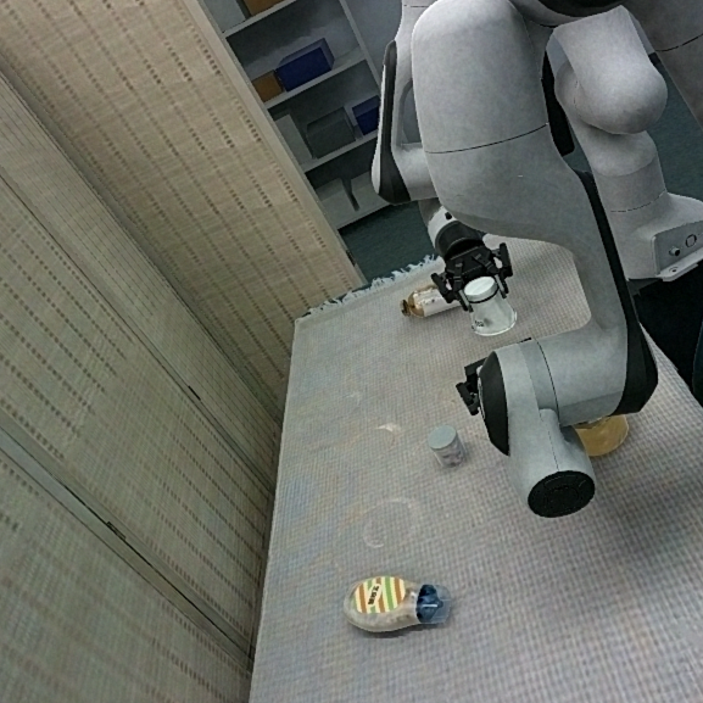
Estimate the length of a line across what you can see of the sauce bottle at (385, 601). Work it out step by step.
Real size ~ 7.0 cm
Edge pixels: (385, 575), (385, 631)
Size in the image = 631 - 575 = 56 px
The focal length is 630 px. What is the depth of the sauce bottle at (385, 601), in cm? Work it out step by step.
Depth = focal length * real size / size in the image = 630 * 7.0 / 56 = 78.8 cm
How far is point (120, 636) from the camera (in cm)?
79.7
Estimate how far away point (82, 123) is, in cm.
149.0
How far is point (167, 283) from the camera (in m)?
1.723
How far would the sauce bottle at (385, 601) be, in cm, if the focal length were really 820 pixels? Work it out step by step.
Depth = focal length * real size / size in the image = 820 * 7.0 / 56 = 102.5 cm
